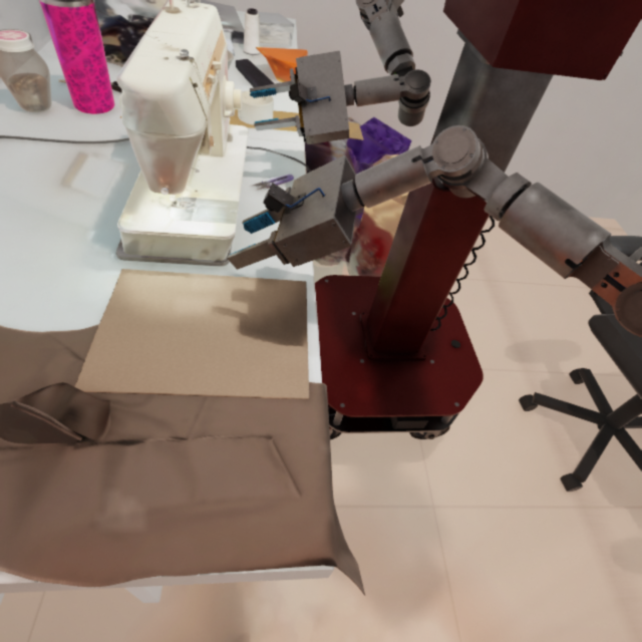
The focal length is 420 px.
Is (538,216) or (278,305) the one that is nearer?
(538,216)

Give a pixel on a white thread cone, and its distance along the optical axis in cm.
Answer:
(248, 38), 133.5 cm

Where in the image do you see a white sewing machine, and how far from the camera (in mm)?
[174,100], 527 mm

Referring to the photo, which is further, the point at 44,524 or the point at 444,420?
the point at 444,420

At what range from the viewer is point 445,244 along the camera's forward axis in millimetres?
905

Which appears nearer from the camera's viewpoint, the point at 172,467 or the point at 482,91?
the point at 172,467

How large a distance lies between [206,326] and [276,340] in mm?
106

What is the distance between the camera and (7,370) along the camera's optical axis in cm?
54.2

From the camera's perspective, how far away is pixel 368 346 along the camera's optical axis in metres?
1.206

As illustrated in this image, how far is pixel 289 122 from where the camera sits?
31.59 inches

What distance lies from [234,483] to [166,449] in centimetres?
9.2

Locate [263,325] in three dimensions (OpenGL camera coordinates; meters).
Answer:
(-0.088, -0.007, -0.646)

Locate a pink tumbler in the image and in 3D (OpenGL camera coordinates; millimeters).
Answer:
(84, 91), at (-531, 515, -951)

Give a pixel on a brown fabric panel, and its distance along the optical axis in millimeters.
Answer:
[111,463], 484 millimeters

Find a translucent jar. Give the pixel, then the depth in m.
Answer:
(33, 82), 0.904 m

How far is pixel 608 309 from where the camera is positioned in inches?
49.62

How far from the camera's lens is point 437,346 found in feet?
4.122

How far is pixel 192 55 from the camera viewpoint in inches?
23.13

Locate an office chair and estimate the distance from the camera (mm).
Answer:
(606, 322), 1210 mm

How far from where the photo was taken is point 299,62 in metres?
0.781

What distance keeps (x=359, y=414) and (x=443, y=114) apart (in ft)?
2.288

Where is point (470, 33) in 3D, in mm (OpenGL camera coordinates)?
(229, 439, -647)

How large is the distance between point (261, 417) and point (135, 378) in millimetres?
174
